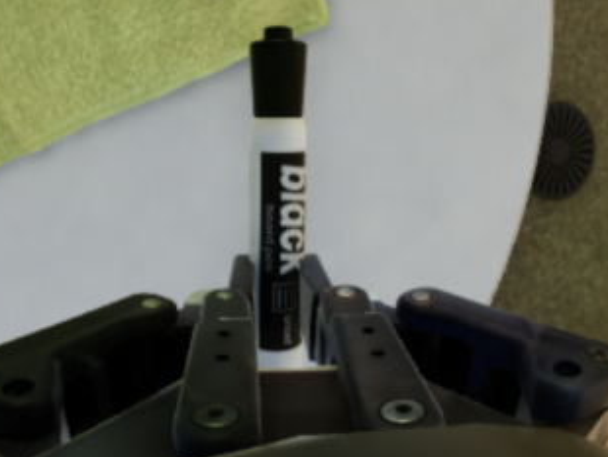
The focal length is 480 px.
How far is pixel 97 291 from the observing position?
223 millimetres

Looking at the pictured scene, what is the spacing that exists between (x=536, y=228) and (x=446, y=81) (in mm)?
925

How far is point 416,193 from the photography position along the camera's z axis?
0.22 metres

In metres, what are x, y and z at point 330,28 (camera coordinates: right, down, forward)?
(0.013, -0.089, 0.200)

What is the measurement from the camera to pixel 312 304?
0.13m

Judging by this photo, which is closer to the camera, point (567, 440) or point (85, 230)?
point (567, 440)

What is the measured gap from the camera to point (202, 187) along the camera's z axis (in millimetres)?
213

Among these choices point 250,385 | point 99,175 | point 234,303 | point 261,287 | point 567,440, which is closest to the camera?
point 567,440

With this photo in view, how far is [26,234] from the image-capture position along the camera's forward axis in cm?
21.3

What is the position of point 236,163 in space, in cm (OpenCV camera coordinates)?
(-3.1, -2.9, 21.2)

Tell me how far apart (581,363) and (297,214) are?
0.299 feet

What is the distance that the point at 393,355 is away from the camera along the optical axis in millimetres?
79

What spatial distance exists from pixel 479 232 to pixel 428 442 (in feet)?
0.71

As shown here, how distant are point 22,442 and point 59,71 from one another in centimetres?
18.0

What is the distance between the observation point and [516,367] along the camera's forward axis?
0.09 metres

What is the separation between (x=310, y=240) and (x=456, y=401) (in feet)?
0.50

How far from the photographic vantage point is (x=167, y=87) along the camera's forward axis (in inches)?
7.79

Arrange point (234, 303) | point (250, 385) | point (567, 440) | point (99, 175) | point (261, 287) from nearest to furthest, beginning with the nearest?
point (567, 440), point (250, 385), point (234, 303), point (261, 287), point (99, 175)

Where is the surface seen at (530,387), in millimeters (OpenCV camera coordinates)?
(42, 30, 79)

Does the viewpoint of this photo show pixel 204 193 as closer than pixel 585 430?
No

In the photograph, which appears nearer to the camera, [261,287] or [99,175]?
[261,287]

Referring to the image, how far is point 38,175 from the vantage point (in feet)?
0.68

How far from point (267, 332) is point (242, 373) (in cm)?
7.7
